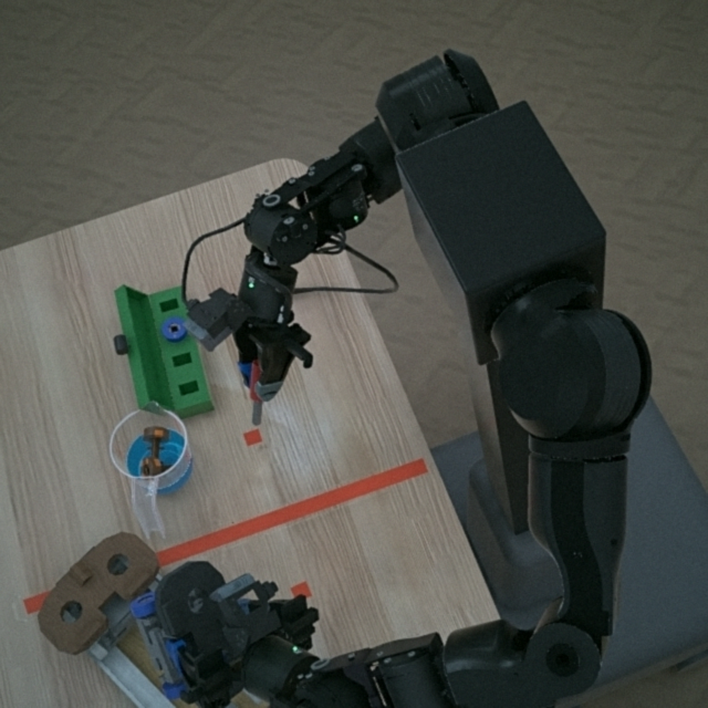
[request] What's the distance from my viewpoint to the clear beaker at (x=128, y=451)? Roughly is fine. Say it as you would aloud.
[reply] One hundred thirty-one centimetres.
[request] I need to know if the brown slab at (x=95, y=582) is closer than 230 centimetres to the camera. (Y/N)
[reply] Y.
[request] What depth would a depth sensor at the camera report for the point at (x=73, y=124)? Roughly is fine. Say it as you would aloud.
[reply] Two hundred fifty-seven centimetres.
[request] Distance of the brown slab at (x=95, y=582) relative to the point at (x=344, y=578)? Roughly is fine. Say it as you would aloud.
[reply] Twenty-eight centimetres.
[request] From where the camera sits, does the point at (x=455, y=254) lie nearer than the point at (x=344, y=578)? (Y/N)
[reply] Y.
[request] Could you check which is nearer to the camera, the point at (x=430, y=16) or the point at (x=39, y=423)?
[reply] The point at (x=39, y=423).
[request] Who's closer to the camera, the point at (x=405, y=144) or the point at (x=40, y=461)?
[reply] The point at (x=405, y=144).
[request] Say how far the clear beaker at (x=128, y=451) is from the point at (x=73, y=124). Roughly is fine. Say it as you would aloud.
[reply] One hundred forty-nine centimetres.
